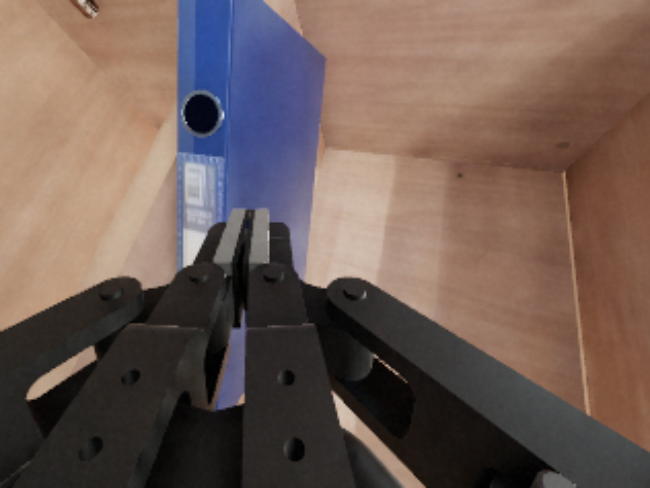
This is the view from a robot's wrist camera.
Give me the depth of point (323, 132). I'd estimate 562 millimetres.
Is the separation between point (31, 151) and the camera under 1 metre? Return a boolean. true
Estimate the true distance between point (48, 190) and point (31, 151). Estimated: 74 millimetres.
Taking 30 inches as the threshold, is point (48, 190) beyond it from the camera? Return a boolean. false
